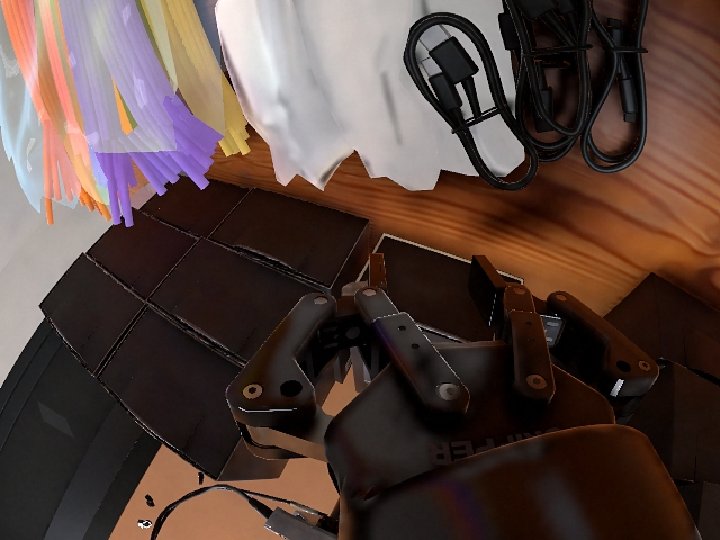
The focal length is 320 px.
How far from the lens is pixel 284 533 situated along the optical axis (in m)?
0.182

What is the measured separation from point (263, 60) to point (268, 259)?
0.403 feet

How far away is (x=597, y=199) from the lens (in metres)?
0.128

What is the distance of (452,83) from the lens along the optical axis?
0.347ft

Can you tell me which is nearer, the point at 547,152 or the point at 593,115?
the point at 593,115

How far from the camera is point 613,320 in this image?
0.163 metres

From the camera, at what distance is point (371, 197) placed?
0.199m

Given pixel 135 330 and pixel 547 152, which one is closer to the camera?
pixel 547 152

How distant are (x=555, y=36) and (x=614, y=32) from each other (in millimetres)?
25

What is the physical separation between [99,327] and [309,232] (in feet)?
0.525

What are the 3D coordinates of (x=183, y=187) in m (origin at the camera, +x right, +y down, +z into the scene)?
(-0.158, -0.074, 0.253)

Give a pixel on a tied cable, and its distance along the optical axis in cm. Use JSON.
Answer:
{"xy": [579, 32], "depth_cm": 6.9}

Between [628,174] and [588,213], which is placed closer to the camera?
[628,174]

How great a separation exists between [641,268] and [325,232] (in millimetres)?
201

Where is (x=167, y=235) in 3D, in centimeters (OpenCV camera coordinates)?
(-14.7, -2.6, 21.4)

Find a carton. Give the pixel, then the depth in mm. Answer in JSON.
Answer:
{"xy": [88, 316], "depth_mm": 165}

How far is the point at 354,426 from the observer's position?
0.231 feet

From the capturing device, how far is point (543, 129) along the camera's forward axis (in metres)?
0.111

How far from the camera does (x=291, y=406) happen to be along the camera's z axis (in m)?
0.073
